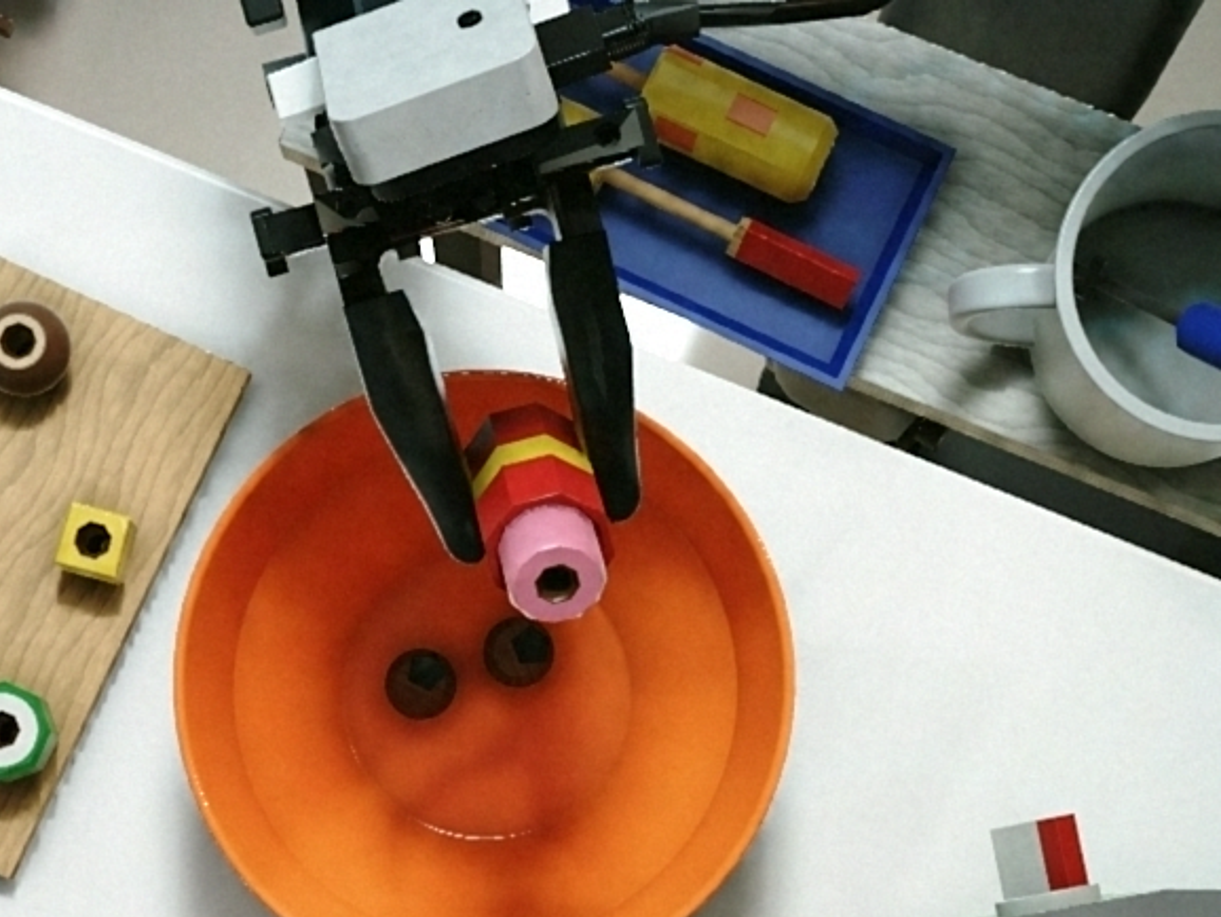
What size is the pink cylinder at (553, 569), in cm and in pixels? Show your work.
True span ≈ 2.6 cm
Opposite edges: (538, 507), (566, 618)
Span in pixels = √((566 − 538)² + (618 − 507)²) = 114 px
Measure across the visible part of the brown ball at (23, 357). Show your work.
True span ≈ 2.5 cm
Opposite edges: (23, 300), (23, 395)
Span in pixels = 395 − 300 = 95 px
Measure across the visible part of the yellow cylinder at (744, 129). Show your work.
True span ≈ 5.6 cm
Opposite edges: (646, 84), (823, 166)
Span in pixels = √((823 − 646)² + (166 − 84)²) = 195 px
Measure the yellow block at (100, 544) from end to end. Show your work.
True span ≈ 1.9 cm
Opposite edges: (61, 534), (130, 552)
Span in pixels = √((130 − 61)² + (552 − 534)²) = 71 px
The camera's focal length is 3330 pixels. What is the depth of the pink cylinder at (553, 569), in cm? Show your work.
Depth = focal length × true span / span in pixels = 3330 × 2.6 / 114 = 75.9 cm
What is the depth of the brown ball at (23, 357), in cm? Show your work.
Depth = focal length × true span / span in pixels = 3330 × 2.5 / 95 = 87.6 cm
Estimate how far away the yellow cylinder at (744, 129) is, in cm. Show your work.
Depth = focal length × true span / span in pixels = 3330 × 5.6 / 195 = 95.6 cm
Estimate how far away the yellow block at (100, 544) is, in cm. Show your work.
Depth = focal length × true span / span in pixels = 3330 × 1.9 / 71 = 89.1 cm
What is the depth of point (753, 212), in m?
0.982
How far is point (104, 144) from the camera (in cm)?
90.9
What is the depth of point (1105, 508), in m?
1.712
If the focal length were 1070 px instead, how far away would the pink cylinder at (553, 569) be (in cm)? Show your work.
Depth = focal length × true span / span in pixels = 1070 × 2.6 / 114 = 24.4 cm
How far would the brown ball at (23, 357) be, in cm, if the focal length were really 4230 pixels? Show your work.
Depth = focal length × true span / span in pixels = 4230 × 2.5 / 95 = 111.3 cm
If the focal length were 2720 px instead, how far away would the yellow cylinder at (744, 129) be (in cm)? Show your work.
Depth = focal length × true span / span in pixels = 2720 × 5.6 / 195 = 78.1 cm
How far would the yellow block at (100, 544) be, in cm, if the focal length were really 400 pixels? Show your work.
Depth = focal length × true span / span in pixels = 400 × 1.9 / 71 = 10.7 cm
